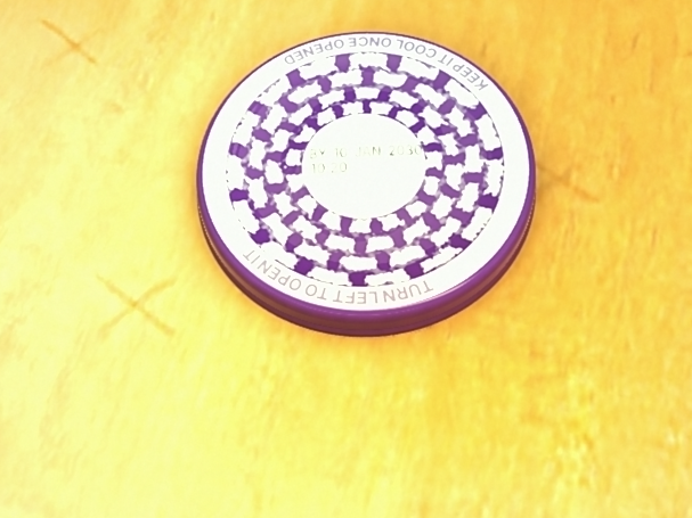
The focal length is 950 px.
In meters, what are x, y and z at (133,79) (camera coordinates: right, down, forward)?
(-0.046, -0.039, 0.204)

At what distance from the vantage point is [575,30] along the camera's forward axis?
0.206m

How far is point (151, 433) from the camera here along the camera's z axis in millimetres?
168

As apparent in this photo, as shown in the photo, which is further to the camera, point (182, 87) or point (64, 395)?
point (182, 87)

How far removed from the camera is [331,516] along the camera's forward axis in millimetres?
160

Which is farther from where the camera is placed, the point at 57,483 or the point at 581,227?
the point at 581,227

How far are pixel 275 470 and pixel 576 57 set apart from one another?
4.21 inches

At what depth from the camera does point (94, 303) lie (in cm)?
18.0

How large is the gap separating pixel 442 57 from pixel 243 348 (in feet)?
0.236

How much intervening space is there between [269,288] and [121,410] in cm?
3.5

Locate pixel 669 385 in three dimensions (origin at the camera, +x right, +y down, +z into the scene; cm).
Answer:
(5.7, 2.2, 16.9)

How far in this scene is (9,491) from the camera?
0.537 ft

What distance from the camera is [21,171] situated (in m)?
0.194

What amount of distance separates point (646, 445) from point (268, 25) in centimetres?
11.7

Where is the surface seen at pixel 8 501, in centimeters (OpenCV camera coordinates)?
(-5.9, 4.3, 16.3)

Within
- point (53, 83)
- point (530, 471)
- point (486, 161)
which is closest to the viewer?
point (530, 471)

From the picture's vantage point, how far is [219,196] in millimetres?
181

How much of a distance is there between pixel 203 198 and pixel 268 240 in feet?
0.051

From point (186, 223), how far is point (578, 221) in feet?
0.251

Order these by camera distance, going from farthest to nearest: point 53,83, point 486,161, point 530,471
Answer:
point 53,83, point 486,161, point 530,471

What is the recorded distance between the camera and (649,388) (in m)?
0.169

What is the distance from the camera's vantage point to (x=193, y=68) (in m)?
0.205
